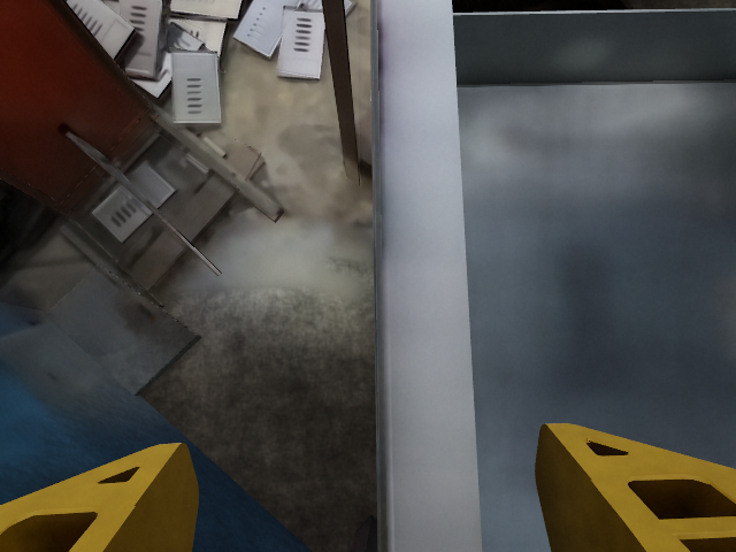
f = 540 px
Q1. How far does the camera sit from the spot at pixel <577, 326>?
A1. 167 mm.

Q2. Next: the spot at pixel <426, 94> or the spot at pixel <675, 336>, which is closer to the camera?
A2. The spot at pixel <426, 94>.

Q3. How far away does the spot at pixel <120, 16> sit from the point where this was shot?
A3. 1074 mm.

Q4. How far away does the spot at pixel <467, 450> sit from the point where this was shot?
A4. 71 mm.

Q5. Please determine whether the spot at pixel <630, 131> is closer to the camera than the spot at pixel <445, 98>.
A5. No.

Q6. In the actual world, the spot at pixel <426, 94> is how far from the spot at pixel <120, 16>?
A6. 1214 mm.

